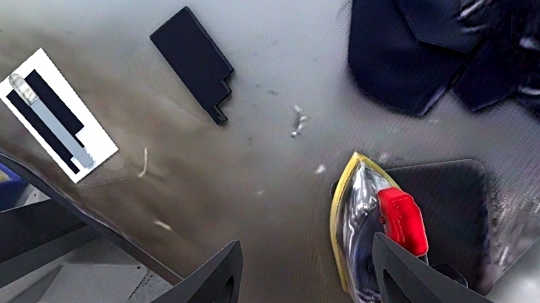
Q: Compute the distance along the gripper's forward axis from the finger tips to pixel column 504, row 169. Measure in centimetres.
A: 21.1 centimeters
Q: What distance along the pointing axis separates the jaws from pixel column 319, row 24? Measure in centimetres.
A: 26.5 centimeters
Q: How far across, left or right, is pixel column 504, row 169 from the jaws? Measure in centimetres.
A: right by 26.8 centimeters
Q: How far is the fingertip position from pixel column 189, row 163? Measure in centimetres.
A: 27.1 centimeters
Q: For alignment with pixel column 319, row 24, what lateral step should the arm take? Measure in centimetres.
A: right by 1.9 centimeters
